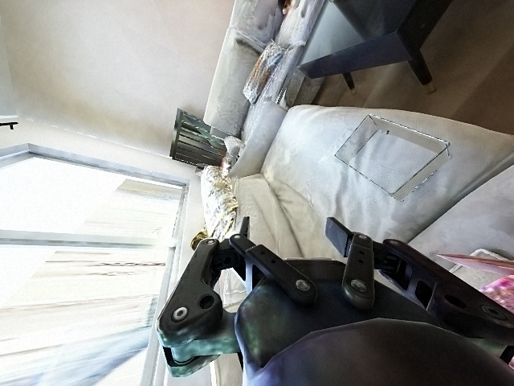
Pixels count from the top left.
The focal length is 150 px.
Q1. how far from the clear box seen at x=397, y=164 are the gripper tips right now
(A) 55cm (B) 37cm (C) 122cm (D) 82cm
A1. (B)

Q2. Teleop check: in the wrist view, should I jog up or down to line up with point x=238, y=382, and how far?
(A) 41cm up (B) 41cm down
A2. (B)

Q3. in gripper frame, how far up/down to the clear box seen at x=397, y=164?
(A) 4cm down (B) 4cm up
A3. (B)

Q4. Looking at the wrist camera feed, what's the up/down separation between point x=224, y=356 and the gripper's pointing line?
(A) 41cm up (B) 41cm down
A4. (B)

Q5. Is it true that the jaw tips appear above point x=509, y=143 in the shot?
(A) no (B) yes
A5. (A)

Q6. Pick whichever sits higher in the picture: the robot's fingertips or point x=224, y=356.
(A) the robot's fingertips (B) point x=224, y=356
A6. (A)

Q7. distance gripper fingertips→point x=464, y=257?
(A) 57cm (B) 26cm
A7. (B)

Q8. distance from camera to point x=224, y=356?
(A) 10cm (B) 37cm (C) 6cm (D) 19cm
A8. (B)

